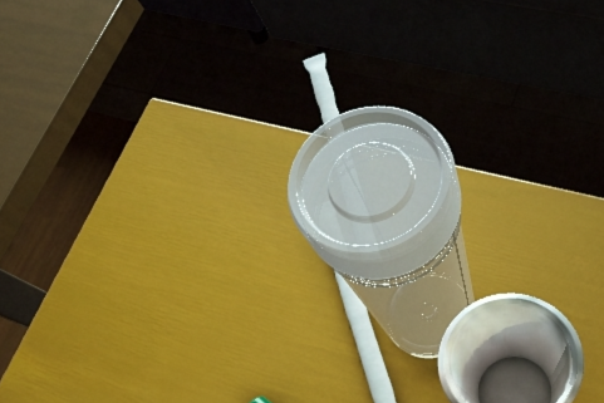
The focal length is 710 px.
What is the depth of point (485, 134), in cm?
138.6
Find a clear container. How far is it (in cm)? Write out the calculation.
Position in the image: (384, 239)
Endpoints: (340, 274), (456, 175)
Span in pixels = sqrt((456 - 340)^2 + (274 - 175)^2) = 153 px
Actual span: about 7.0 cm
Distance = focal length * actual span / span in pixels = 710 * 7.0 / 153 = 32.5 cm
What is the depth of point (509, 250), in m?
0.502
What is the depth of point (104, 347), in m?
0.536
